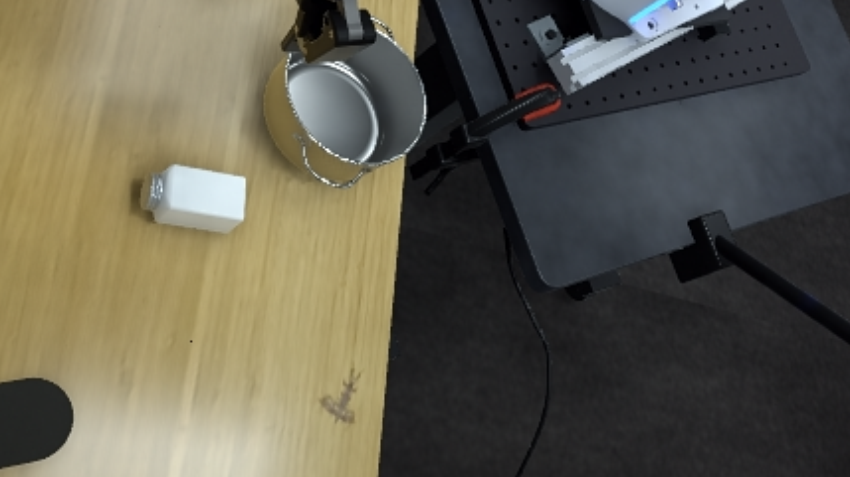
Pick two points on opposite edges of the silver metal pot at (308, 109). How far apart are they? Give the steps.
Actual size ~ 12.7 cm
Opposite edges: (277, 144), (413, 65)
Size in the image = sqrt((413 - 277)**2 + (144 - 65)**2) = 157 px
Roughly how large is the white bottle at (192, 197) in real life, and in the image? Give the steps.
Actual size ~ 5.7 cm
Opposite edges: (162, 192), (243, 206)
Size in the image = sqrt((243 - 162)**2 + (206 - 192)**2) = 82 px
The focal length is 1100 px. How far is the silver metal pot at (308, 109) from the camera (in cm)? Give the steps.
Depth = focal length * actual size / size in the image = 1100 * 12.7 / 157 = 89.0 cm
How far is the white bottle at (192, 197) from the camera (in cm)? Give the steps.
Depth = focal length * actual size / size in the image = 1100 * 5.7 / 82 = 76.5 cm
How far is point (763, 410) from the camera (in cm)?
214.7
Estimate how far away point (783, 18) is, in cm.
137.5
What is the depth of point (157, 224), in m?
0.78
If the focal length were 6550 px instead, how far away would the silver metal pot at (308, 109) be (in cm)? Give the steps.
Depth = focal length * actual size / size in the image = 6550 * 12.7 / 157 = 529.8 cm
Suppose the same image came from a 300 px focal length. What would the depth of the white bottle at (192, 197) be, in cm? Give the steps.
Depth = focal length * actual size / size in the image = 300 * 5.7 / 82 = 20.9 cm
